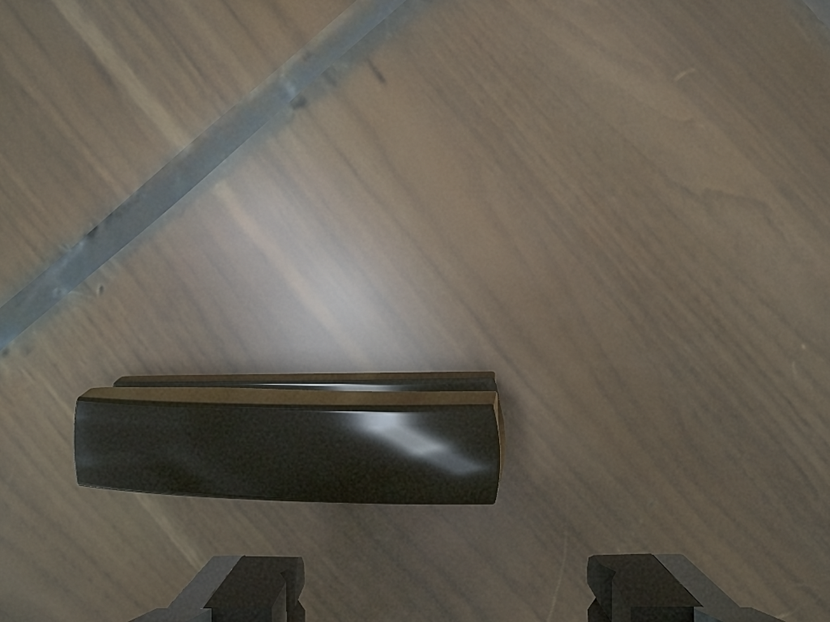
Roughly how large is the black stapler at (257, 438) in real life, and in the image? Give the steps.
True span ≈ 14.4 cm
Edges: (73, 438), (504, 438)
Apparent span = 504 - 73 = 431 px
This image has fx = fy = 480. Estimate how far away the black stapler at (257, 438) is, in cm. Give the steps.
Distance = focal length * true span / apparent span = 480 * 14.4 / 431 = 16.0 cm
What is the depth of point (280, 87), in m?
0.203
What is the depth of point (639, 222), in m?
0.201
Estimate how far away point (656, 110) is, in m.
0.201
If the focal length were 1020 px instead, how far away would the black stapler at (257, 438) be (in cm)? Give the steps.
Distance = focal length * true span / apparent span = 1020 * 14.4 / 431 = 34.1 cm
